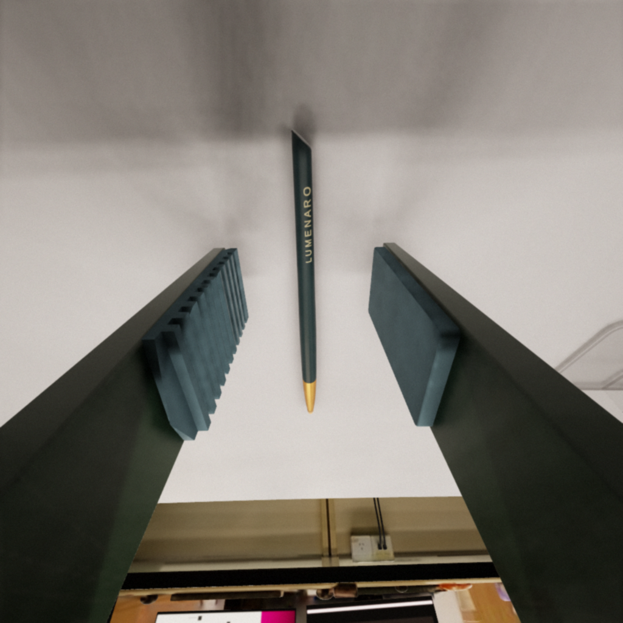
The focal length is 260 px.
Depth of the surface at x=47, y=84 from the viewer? 6.1 cm, roughly.
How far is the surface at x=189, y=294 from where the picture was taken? Depth: 5.2 cm.
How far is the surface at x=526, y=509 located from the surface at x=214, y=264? 6.9 cm
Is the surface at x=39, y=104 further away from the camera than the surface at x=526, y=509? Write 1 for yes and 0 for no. 1
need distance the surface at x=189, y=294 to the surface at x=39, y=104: My estimate is 6.3 cm.
